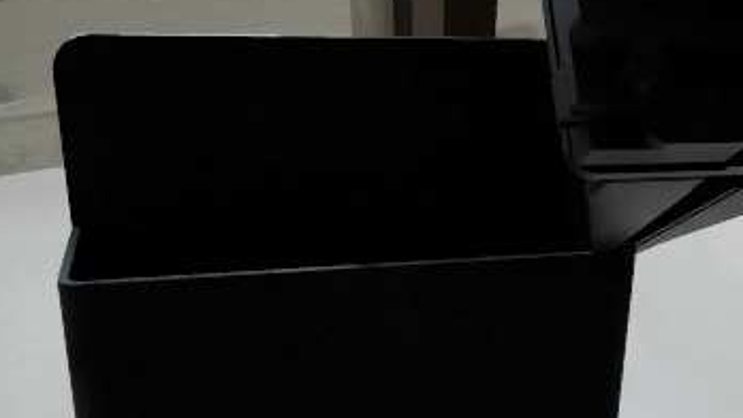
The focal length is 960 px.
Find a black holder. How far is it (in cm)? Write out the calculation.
Location: (278, 286)
Edges: (61, 322), (629, 311)
Span in the image = √((629 - 61)² + (322 - 311)²) = 568 px
Physical span ≈ 12.2 cm
Depth = focal length × physical span / span in the image = 960 × 12.2 / 568 = 20.6 cm
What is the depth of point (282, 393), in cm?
20.8
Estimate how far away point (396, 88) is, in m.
0.23
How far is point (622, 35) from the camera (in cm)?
15.2
